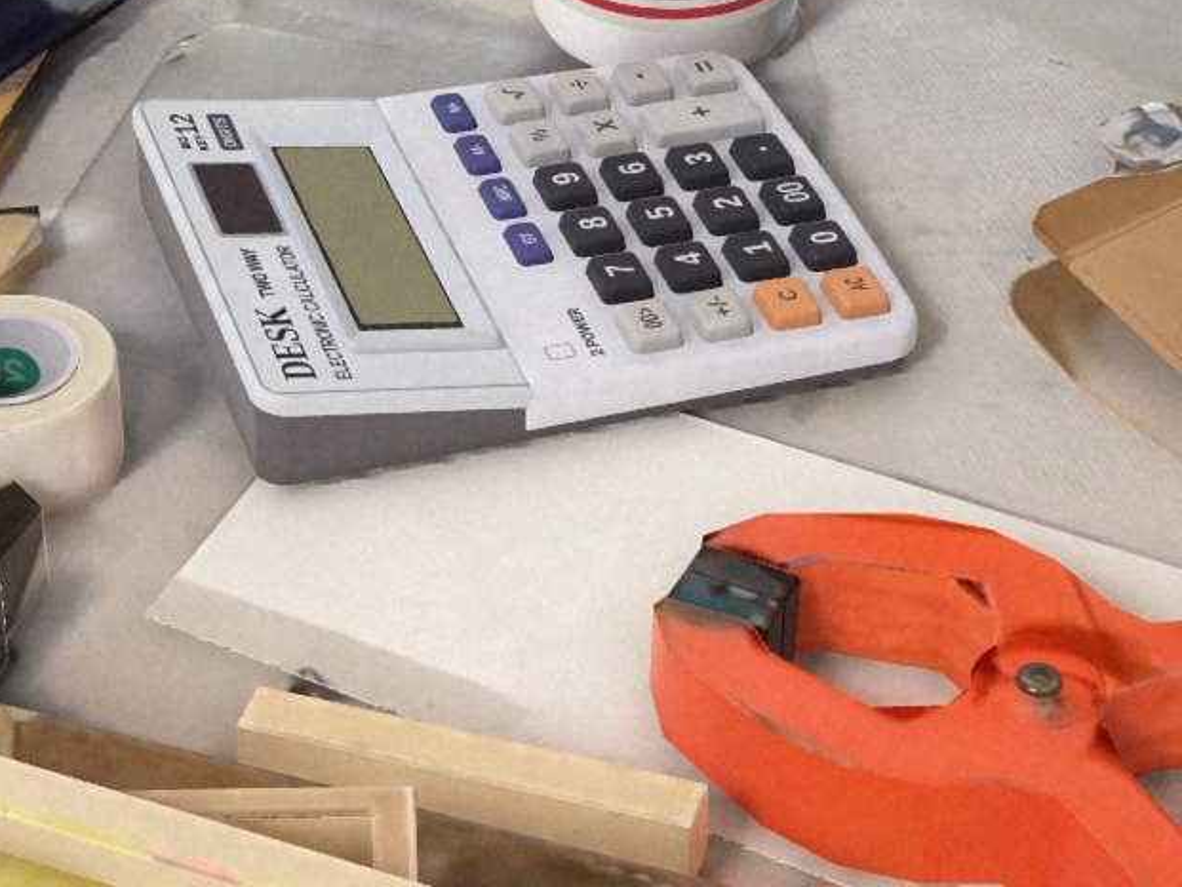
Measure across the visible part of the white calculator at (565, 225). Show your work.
Physical size ~ 14.2 cm
Opposite edges: (183, 299), (827, 176)
Apparent size = sqrt((827 - 183)**2 + (299 - 176)**2) = 656 px
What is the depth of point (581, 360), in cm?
66.8
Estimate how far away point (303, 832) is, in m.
0.482
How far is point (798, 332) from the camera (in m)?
0.678
